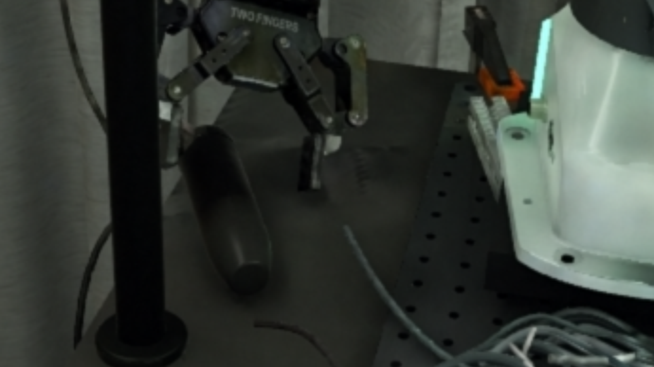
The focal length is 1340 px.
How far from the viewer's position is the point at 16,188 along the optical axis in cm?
139.0

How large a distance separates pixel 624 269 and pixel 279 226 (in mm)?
245

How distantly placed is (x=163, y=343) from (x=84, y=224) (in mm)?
728

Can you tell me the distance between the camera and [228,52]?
82.6cm

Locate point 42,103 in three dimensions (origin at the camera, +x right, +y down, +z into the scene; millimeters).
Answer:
(-288, -82, 1388)

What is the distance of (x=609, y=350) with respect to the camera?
73.8cm

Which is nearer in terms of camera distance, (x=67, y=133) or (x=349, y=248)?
(x=349, y=248)

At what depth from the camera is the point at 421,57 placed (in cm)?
129.8

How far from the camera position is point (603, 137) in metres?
0.729

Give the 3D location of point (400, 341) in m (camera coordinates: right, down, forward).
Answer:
(0.042, 0.089, 0.757)

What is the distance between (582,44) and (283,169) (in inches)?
10.15

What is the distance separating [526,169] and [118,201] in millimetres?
253

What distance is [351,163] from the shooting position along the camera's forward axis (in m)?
0.947

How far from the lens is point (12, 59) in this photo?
1335 mm

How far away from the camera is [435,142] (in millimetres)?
974

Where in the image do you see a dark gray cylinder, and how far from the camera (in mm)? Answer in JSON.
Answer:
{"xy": [243, 275], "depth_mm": 795}

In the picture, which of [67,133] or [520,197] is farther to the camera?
[67,133]

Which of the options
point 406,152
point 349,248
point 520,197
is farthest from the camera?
point 406,152
